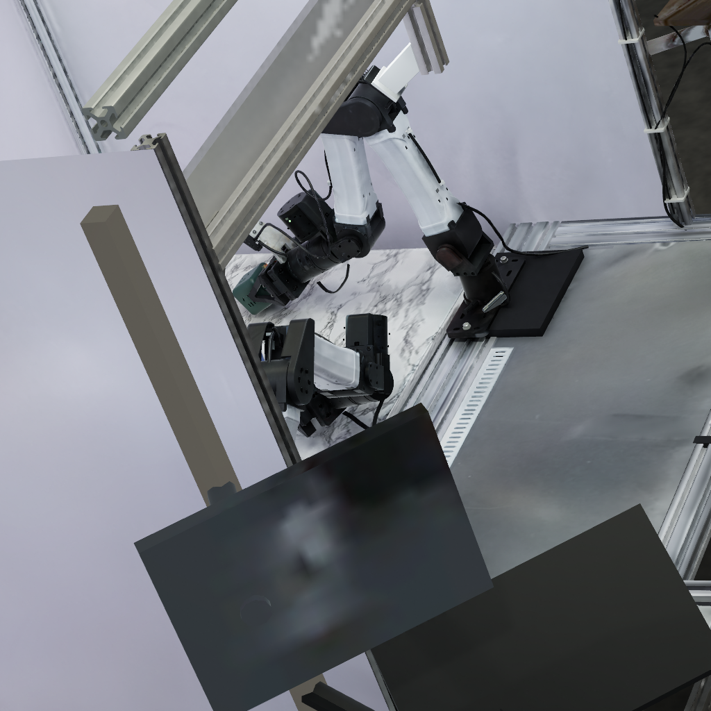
Q1. Find the distance between the point at [614, 706] and the camera. [feet] Just the number.
A1. 8.2

Q2. What's the difference between how far the point at [320, 62] is and how far the point at [155, 78] is from the camera, in feet? Just the number.
A2. 1.3

Q3. please estimate depth for the point at [559, 656]
[feet] Just the number.
A3. 8.3

Q4. Is the point at [509, 298] farther from the camera than the point at [230, 137]? Write 1 for yes and 0 for no.
A4. 1

Q5. Find the distance between the point at [320, 62] and the point at [155, 78]. [feet] Just the number.
A5. 1.4

Q6. What's the camera depth reading for the point at [582, 311], in feet? Just the number.
A6. 12.1

